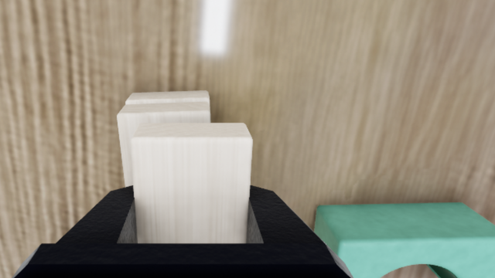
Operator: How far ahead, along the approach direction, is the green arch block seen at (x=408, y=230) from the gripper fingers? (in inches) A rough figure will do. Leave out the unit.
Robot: 1
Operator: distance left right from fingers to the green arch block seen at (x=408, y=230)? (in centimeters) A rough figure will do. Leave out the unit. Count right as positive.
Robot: 8
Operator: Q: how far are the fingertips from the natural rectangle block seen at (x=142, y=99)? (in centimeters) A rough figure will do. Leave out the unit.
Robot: 5
